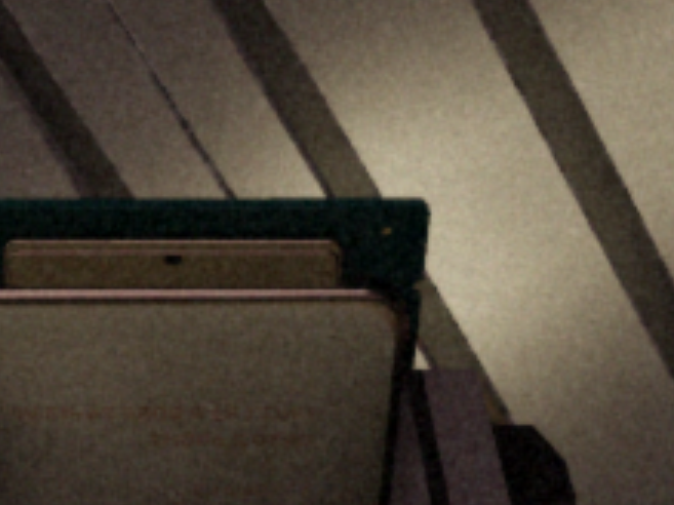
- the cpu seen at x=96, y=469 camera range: 168 mm
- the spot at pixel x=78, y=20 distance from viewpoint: 320 mm
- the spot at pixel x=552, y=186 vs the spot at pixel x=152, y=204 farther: the spot at pixel x=552, y=186
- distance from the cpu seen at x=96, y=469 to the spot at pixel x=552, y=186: 189 mm
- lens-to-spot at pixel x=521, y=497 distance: 156 mm
